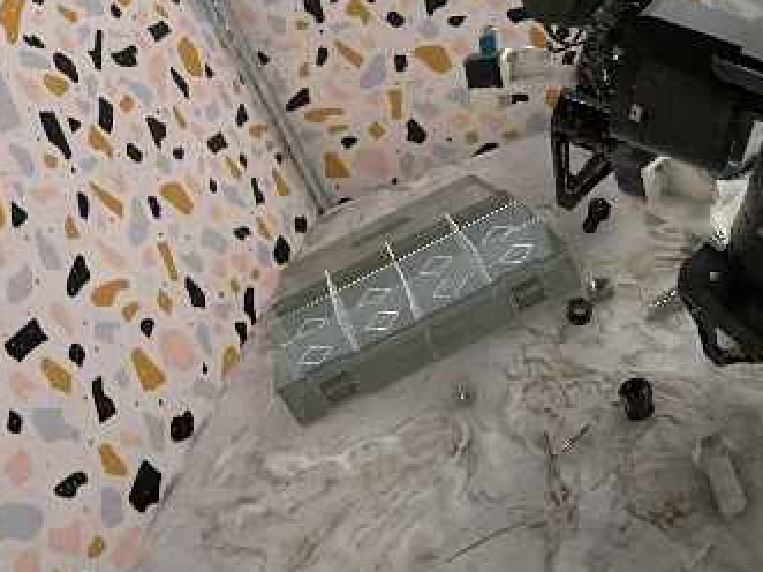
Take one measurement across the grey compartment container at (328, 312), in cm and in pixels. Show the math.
Physical size ≈ 31.0 cm
Edge pixels: (271, 359), (556, 216)
Apparent size = √((556 − 271)² + (359 − 216)²) = 319 px
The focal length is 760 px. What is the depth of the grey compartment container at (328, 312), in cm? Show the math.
Distance from the camera = focal length × physical size ÷ apparent size = 760 × 31.0 ÷ 319 = 73.9 cm
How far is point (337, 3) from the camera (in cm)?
111.3
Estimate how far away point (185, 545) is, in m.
0.60
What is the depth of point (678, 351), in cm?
55.7
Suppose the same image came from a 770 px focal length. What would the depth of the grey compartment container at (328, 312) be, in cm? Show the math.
Distance from the camera = focal length × physical size ÷ apparent size = 770 × 31.0 ÷ 319 = 74.8 cm
